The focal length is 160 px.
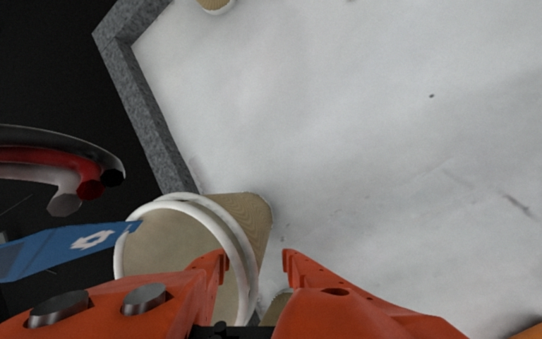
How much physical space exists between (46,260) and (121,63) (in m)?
0.22

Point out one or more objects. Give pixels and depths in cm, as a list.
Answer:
- beige paper cup (256, 209): 12.2 cm

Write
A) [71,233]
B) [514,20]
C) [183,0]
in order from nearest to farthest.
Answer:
[71,233] < [514,20] < [183,0]

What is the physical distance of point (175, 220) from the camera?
0.375 ft

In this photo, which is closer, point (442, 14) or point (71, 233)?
point (71, 233)

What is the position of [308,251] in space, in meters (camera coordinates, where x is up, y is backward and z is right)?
(-0.080, -0.157, 0.036)

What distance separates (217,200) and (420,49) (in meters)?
0.19

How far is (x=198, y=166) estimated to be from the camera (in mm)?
188

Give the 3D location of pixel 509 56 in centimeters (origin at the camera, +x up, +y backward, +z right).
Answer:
(7.8, -11.1, 16.5)

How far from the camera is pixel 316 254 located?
0.15 meters

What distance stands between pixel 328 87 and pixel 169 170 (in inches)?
7.19

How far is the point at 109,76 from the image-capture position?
4.057 ft

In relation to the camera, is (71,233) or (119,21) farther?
(119,21)

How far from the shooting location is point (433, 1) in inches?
4.73

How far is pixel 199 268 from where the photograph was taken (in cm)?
6.3

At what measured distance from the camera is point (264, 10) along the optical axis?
0.512 feet

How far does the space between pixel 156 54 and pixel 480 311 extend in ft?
1.30

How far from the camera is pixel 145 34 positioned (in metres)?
0.20
